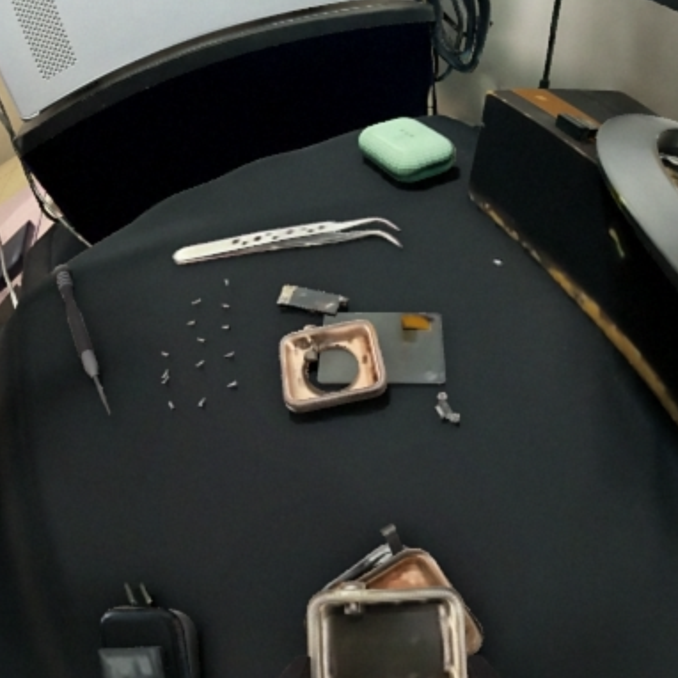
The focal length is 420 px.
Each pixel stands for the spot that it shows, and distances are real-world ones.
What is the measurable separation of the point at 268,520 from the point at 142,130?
0.879ft

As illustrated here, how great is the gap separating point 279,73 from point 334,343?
22.6 centimetres

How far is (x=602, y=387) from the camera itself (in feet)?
0.495

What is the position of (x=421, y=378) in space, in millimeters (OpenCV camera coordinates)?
(32, 15, 160)

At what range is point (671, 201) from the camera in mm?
105

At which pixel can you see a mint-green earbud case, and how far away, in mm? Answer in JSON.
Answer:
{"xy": [416, 153], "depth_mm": 221}

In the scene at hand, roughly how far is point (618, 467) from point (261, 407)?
0.141 metres

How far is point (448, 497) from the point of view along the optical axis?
0.134 meters

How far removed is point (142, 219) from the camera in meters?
0.252

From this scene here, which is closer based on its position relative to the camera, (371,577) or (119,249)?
(371,577)

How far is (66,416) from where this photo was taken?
6.77 inches

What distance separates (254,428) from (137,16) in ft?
0.862

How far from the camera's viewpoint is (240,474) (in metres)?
0.148

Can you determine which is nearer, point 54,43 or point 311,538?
point 311,538

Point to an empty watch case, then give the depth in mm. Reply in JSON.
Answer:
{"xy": [357, 671], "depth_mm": 80}

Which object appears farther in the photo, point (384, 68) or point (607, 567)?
point (384, 68)

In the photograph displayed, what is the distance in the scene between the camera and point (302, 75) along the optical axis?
0.916 feet

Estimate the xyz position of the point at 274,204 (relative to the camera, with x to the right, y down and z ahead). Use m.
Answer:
(-0.038, -0.078, 0.239)

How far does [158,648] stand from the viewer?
3.84 inches
